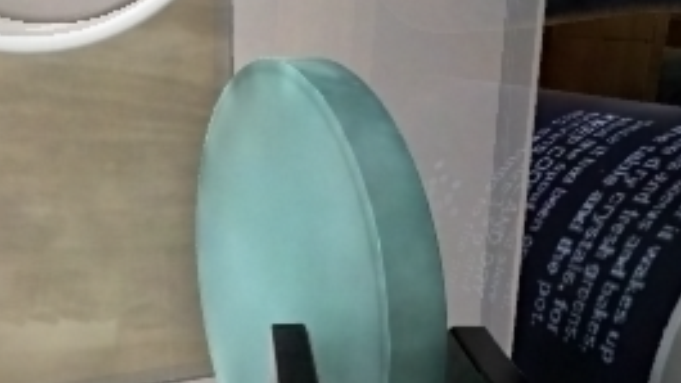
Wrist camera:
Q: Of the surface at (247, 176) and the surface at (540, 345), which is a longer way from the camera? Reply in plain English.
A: I think the surface at (247, 176).
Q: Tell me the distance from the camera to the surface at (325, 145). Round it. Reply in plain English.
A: 0.17 meters.
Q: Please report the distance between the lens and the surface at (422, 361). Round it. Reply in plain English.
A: Its depth is about 0.16 meters.
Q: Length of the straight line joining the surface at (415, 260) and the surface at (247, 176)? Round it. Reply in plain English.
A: 0.07 meters
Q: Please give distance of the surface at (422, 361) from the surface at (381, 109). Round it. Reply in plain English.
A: Approximately 0.05 meters.
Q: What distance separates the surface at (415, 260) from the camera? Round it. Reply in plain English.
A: 0.16 meters.
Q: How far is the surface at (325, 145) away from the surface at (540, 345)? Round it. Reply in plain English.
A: Around 0.06 meters.
